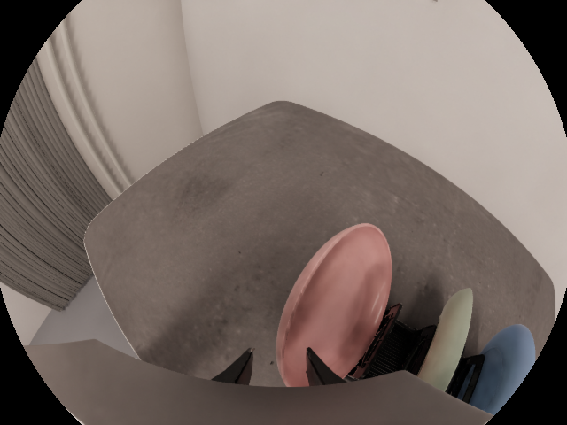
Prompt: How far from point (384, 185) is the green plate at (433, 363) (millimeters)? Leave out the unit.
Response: 391

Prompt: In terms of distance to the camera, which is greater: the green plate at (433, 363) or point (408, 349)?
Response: point (408, 349)

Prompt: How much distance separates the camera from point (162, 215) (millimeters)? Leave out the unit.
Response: 352

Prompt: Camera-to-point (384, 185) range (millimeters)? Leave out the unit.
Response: 424

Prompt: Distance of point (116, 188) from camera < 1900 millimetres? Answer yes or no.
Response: yes

